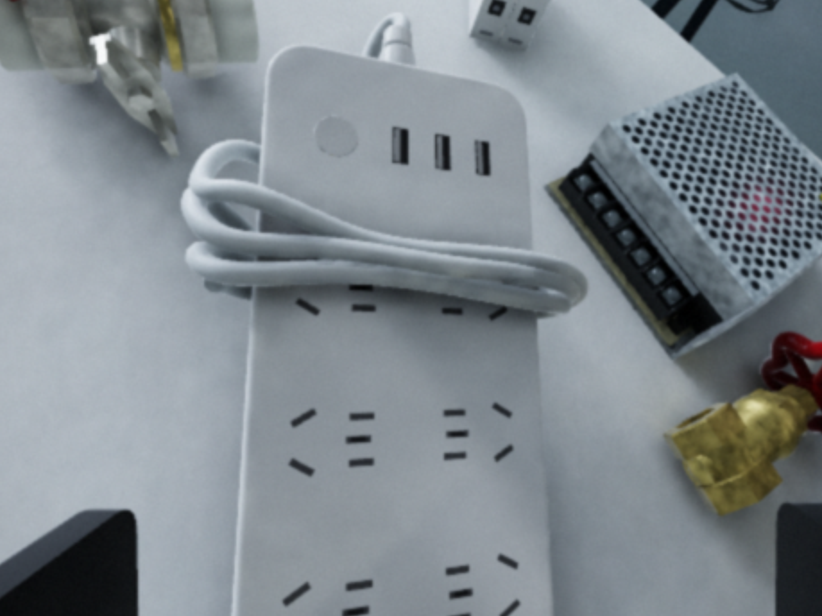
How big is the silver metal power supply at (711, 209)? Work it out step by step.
Real size ~ 9.9 cm
Edge pixels: (634, 112), (778, 292)
Size in pixels = sqrt((778 - 634)**2 + (292 - 112)**2) = 231 px
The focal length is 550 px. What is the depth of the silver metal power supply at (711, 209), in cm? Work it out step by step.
Distance = focal length * real size / size in pixels = 550 * 9.9 / 231 = 23.6 cm
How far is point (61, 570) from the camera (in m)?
0.060
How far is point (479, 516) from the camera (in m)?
0.153
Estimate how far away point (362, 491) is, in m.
0.142
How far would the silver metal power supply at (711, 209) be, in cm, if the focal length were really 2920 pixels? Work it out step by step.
Distance = focal length * real size / size in pixels = 2920 * 9.9 / 231 = 125.1 cm
